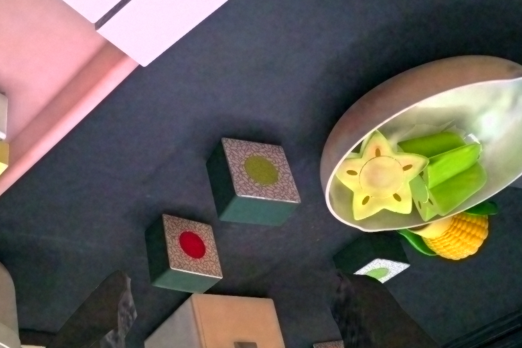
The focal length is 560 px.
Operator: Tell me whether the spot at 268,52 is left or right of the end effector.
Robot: right
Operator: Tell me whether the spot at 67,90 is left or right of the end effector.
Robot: left
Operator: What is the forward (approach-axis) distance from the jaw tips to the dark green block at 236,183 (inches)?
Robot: approximately 4.5 inches
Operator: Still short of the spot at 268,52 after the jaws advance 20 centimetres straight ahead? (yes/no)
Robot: no
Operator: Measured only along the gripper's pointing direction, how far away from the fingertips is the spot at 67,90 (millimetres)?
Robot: approximately 119 millimetres
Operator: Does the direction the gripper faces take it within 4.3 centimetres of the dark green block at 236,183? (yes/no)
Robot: no
